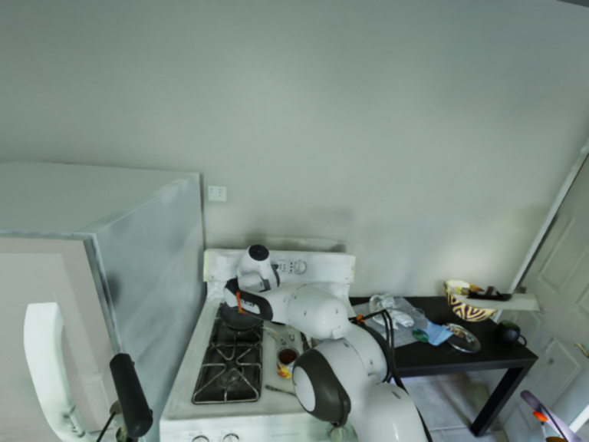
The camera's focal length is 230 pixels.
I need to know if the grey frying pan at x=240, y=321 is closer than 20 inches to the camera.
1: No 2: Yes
1
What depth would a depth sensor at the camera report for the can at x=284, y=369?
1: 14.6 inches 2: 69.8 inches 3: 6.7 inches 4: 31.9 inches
4
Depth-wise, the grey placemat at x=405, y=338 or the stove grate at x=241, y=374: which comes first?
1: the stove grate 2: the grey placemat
1
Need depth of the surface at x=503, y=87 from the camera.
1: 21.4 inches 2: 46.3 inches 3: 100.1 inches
2
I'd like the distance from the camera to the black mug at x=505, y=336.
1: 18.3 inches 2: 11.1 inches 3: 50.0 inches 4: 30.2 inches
3
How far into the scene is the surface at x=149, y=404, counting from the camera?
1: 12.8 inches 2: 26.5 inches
2
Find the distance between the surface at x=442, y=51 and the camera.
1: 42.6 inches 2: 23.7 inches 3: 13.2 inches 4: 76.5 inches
1
